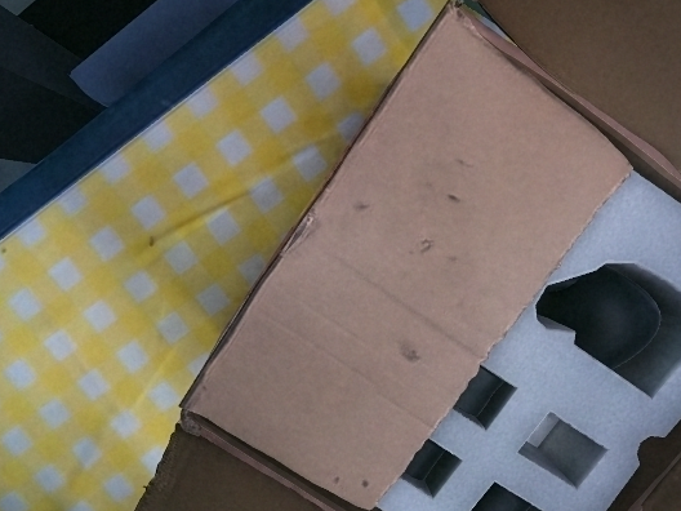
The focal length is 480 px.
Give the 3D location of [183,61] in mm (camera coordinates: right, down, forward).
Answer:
(-154, -186, 462)

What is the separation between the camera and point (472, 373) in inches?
13.31

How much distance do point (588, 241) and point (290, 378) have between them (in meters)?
0.23

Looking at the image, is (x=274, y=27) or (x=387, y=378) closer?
(x=387, y=378)

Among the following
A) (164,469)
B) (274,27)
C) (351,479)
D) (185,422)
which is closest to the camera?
(164,469)

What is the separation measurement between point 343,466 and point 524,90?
0.28 m

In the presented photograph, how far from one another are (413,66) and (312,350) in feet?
0.64

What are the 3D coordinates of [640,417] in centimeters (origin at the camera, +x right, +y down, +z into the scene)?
(21.7, 12.1, 36.6)

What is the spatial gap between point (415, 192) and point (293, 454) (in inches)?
7.91

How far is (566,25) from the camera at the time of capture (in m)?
0.28

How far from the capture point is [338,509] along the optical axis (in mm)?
344

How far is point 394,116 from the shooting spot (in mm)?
313

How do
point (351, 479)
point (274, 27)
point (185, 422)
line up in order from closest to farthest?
1. point (185, 422)
2. point (351, 479)
3. point (274, 27)

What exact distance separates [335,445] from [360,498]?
0.05 meters

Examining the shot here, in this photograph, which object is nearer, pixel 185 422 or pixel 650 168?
pixel 185 422

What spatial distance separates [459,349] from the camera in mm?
335

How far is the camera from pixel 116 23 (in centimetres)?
104.5

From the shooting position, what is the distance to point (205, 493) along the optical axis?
0.913 feet

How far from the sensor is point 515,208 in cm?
33.0

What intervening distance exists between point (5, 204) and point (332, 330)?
0.37m

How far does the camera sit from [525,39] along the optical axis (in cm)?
30.7

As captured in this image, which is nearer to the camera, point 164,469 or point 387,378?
point 164,469

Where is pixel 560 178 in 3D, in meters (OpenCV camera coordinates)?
(0.142, -0.049, 0.332)
